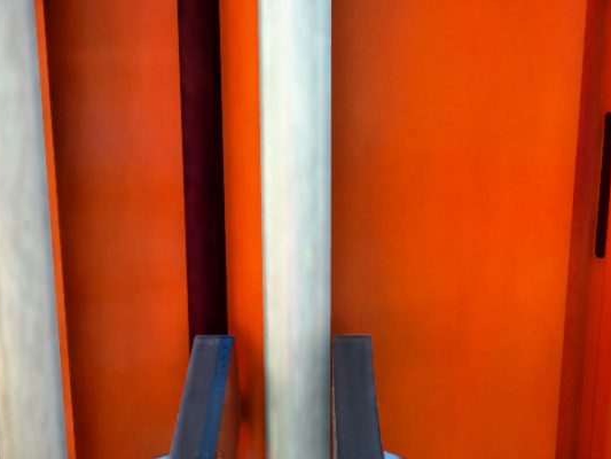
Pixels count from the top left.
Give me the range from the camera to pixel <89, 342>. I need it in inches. 5.7 in from the camera.
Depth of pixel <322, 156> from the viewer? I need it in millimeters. I'd say 120 mm.
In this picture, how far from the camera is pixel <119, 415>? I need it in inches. I'd estimate 5.9 in.
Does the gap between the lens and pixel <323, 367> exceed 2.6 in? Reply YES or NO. YES.
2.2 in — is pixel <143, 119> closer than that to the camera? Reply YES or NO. NO.
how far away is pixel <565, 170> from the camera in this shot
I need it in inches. Looks like 6.5 in.
